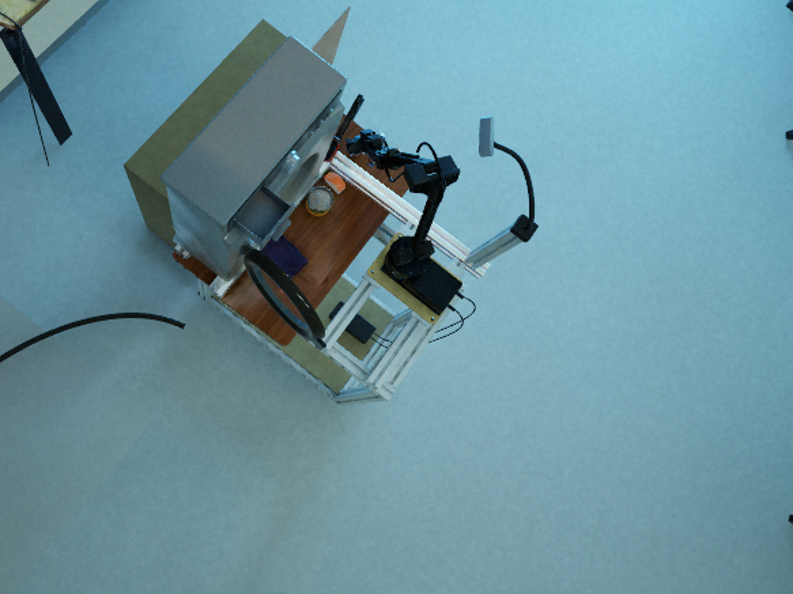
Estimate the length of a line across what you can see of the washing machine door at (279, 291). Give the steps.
Physical size ≈ 24.9 cm
Edges: (244, 252), (323, 339)
Apparent size = √((323 − 244)² + (339 − 252)²) = 118 px
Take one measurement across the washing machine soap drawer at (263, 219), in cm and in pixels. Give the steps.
Physical size ≈ 9.8 cm
Edges: (248, 237), (281, 198)
Apparent size = √((281 − 248)² + (237 − 198)²) = 51 px
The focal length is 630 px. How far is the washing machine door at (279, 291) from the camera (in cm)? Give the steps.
Depth = focal length × physical size ÷ apparent size = 630 × 24.9 ÷ 118 = 132.9 cm
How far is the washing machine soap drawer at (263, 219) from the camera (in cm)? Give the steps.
Depth = focal length × physical size ÷ apparent size = 630 × 9.8 ÷ 51 = 121.1 cm
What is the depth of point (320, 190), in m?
1.63
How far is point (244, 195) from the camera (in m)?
1.13
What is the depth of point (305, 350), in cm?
218.6
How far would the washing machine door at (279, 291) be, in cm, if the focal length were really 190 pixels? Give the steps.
Depth = focal length × physical size ÷ apparent size = 190 × 24.9 ÷ 118 = 40.1 cm
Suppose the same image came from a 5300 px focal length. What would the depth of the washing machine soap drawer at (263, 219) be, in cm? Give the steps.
Depth = focal length × physical size ÷ apparent size = 5300 × 9.8 ÷ 51 = 1018.4 cm
